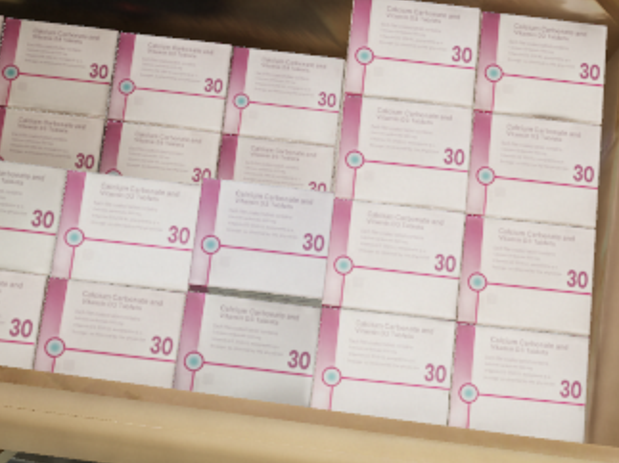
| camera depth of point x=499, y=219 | 590 millimetres. |
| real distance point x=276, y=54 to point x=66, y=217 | 176 millimetres. |
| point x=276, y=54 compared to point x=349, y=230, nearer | Point x=349, y=230. |
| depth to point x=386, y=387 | 571 millimetres. |
